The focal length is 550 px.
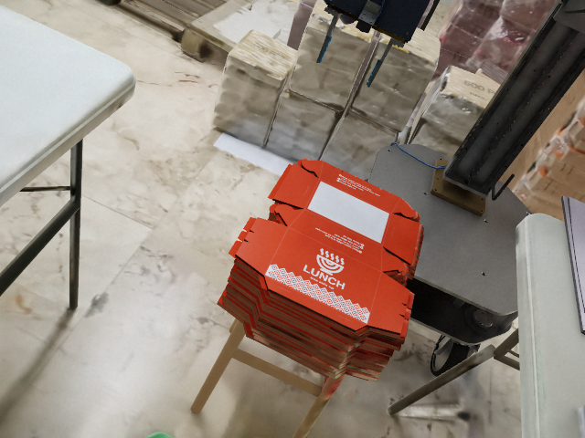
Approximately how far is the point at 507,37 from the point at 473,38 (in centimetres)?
13.2

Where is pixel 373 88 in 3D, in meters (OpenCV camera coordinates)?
(0.285, -0.461, 1.934)

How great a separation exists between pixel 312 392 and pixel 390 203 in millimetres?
447

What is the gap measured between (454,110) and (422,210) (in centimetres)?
48.8

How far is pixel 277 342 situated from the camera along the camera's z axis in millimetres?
1014

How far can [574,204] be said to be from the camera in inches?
45.41

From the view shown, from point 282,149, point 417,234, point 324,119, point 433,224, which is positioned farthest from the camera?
point 282,149

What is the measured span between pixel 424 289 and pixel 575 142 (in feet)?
2.315

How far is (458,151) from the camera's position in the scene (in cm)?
156.9

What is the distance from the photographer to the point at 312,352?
1.006 meters

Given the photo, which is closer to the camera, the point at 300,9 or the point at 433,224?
the point at 433,224

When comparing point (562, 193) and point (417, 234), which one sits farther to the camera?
point (562, 193)

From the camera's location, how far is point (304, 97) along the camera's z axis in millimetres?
2028

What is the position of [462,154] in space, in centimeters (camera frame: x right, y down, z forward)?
(48.1, -18.2, 155.1)

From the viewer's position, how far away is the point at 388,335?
961mm

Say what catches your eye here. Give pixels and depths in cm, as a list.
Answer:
- wrapped beige bundles (249, 92): 204.6 cm

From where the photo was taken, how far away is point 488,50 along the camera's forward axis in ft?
7.532

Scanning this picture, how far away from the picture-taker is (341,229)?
43.06 inches
